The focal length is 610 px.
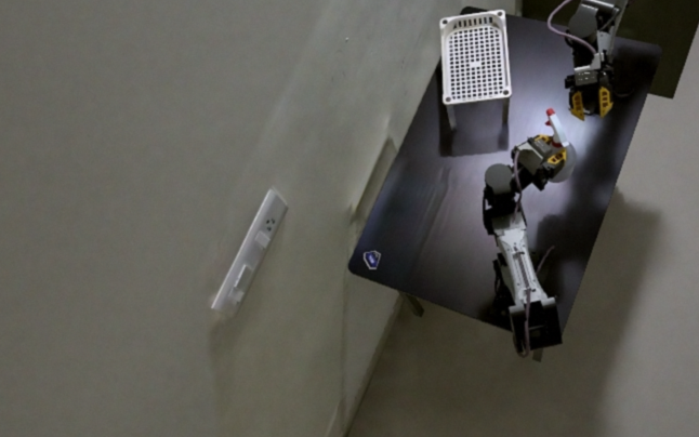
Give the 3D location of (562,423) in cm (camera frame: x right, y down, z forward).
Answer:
(74.6, 71.5, 203.5)

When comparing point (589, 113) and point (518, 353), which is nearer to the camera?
point (518, 353)

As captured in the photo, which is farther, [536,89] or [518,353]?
[536,89]

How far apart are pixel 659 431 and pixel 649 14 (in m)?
1.686

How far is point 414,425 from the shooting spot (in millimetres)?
2164

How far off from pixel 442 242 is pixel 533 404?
2.758 feet

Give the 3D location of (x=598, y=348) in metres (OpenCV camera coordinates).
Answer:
(0.896, 0.465, 2.094)

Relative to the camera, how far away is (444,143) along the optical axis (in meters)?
1.753

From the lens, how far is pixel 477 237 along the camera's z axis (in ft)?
5.320

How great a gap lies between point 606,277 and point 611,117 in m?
0.761

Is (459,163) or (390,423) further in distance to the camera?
(390,423)

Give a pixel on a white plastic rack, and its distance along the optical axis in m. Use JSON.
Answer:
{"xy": [446, 30], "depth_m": 1.730}

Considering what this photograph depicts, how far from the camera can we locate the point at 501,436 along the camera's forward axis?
2072 millimetres

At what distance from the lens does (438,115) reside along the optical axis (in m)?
1.792

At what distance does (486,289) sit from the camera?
156.3 cm

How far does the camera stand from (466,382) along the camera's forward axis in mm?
2172

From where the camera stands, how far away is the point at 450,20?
5.639 ft

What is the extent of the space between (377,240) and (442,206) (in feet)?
0.672
